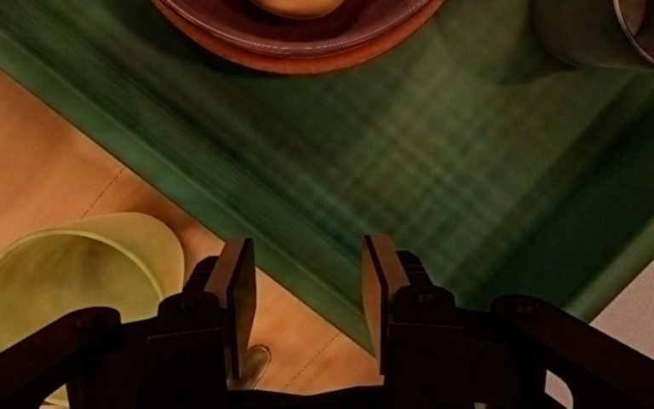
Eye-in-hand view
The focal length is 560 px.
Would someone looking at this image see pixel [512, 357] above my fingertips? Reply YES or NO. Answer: NO.
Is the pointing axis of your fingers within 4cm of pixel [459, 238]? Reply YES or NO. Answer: NO.
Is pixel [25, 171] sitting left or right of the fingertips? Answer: Left.
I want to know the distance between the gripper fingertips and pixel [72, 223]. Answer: 13.1cm.
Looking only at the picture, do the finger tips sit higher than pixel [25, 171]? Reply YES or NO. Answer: NO.
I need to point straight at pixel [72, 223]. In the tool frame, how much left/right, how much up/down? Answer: Left: 9.9cm and down: 1.2cm.
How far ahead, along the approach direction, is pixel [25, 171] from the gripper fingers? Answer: 15.5cm.
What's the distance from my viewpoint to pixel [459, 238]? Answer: 30.7cm.
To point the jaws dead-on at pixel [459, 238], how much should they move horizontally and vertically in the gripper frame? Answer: Right: 8.2cm and down: 4.2cm.
